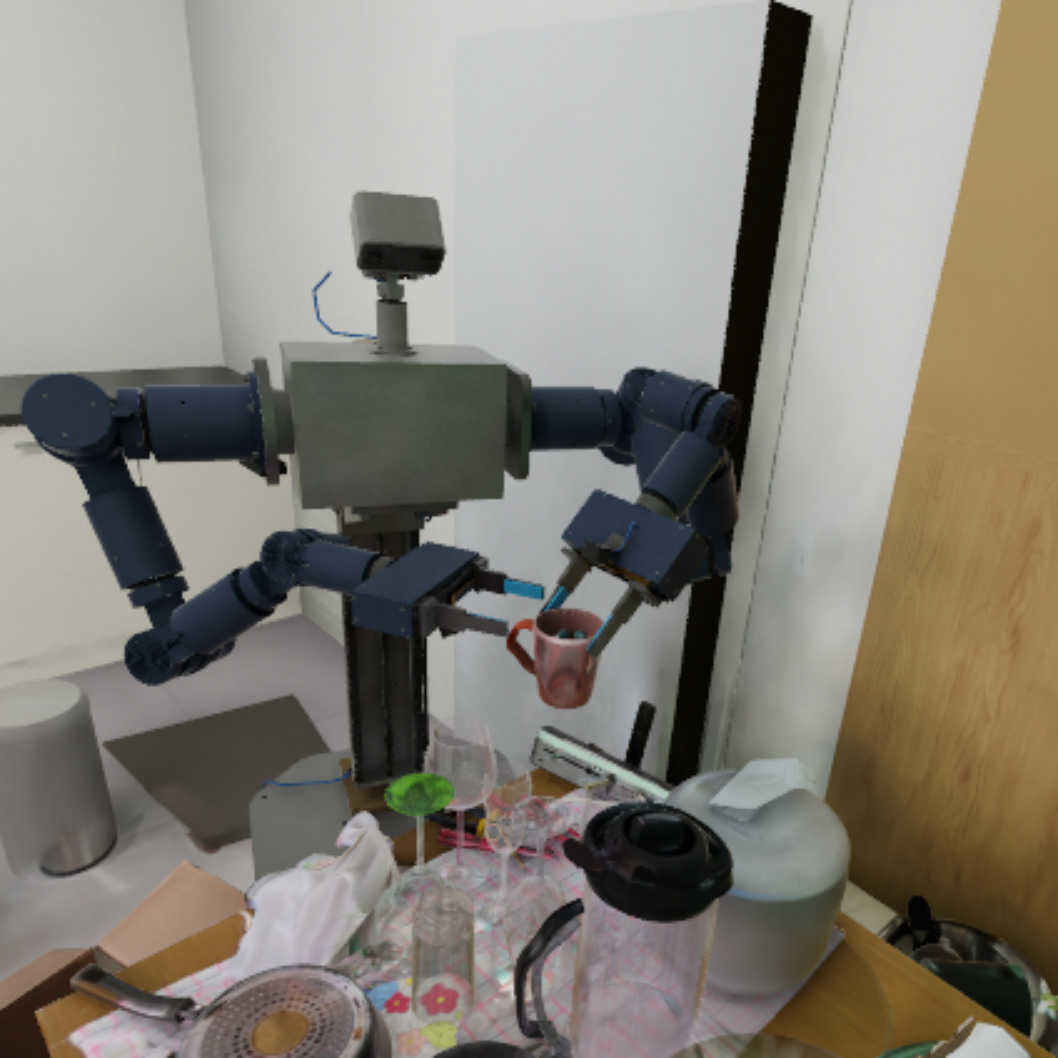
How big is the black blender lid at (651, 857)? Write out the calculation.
Physical span ≈ 14.0 cm
Opposite edges: (610, 806), (697, 915)
Span in pixels = √((697 − 610)² + (915 − 806)²) = 139 px
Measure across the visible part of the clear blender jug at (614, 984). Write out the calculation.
Physical span ≈ 18.7 cm
Opposite edges: (514, 968), (703, 999)
Span in pixels = √((703 − 514)² + (999 − 968)²) = 192 px
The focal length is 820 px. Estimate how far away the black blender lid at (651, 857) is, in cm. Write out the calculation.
Distance from the camera = focal length × physical span ÷ span in pixels = 820 × 14.0 ÷ 139 = 82.6 cm
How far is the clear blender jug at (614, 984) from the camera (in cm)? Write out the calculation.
Distance from the camera = focal length × physical span ÷ span in pixels = 820 × 18.7 ÷ 192 = 79.9 cm
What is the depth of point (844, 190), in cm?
130.8
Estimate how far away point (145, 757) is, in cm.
237.3
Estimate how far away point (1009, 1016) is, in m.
1.118
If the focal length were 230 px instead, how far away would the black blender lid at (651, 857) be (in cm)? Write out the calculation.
Distance from the camera = focal length × physical span ÷ span in pixels = 230 × 14.0 ÷ 139 = 23.2 cm
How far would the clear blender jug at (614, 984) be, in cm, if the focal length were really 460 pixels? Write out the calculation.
Distance from the camera = focal length × physical span ÷ span in pixels = 460 × 18.7 ÷ 192 = 44.8 cm
